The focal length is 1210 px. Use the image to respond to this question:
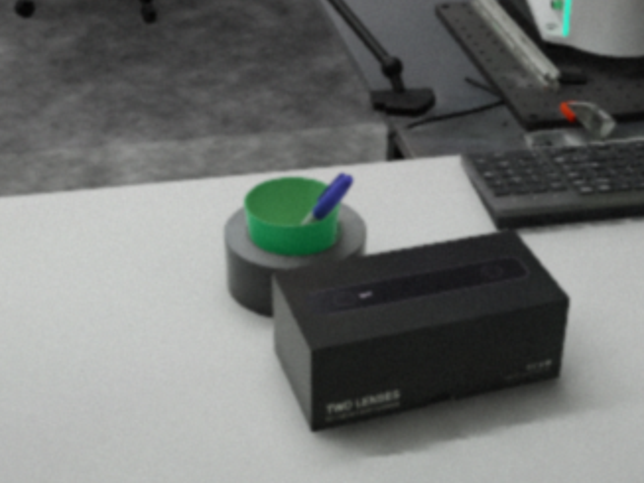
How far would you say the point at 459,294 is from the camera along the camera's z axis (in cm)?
88.8

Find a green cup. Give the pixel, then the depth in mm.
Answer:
[276,221], 1036 mm

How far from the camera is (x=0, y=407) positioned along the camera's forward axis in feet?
2.963

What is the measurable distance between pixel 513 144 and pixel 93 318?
52.4 cm

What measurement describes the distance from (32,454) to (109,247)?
260 mm

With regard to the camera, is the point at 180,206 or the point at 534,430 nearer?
the point at 534,430

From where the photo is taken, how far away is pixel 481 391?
905 mm

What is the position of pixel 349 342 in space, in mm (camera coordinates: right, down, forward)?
(19, 69, 841)

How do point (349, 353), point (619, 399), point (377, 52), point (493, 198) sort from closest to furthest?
point (349, 353) < point (619, 399) < point (493, 198) < point (377, 52)

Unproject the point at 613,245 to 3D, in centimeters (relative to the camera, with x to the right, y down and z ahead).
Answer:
(26.3, 0.4, 108.0)

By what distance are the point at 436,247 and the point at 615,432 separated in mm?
197

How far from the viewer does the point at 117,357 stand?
3.116ft

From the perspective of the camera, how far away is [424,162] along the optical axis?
1.207 metres

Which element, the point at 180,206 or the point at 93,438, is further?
the point at 180,206

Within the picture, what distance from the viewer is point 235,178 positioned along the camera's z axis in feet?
3.869

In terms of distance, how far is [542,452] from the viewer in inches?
33.66

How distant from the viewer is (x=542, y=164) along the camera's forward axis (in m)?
1.174

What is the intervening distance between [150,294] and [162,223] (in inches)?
4.32
